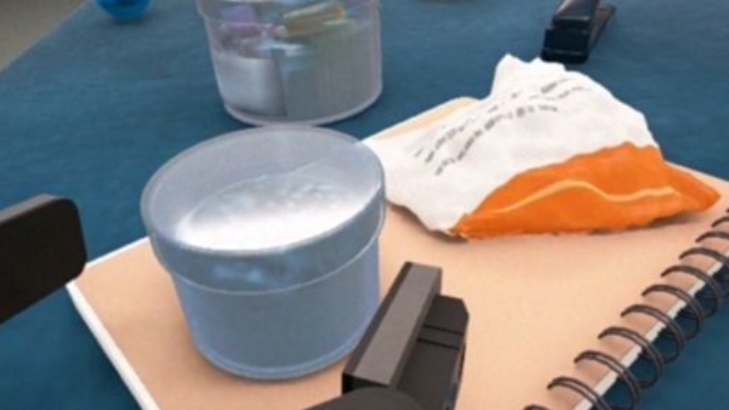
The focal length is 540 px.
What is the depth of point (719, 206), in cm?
18.8
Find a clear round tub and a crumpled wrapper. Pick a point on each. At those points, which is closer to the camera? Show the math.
Clear round tub: pixel (255, 76), depth ~ 27.7 cm
Crumpled wrapper: pixel (521, 170), depth ~ 17.7 cm
Compare the depths: 17.7 < 27.7
Closer: crumpled wrapper
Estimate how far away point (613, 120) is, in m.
0.192
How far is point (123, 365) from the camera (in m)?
0.150
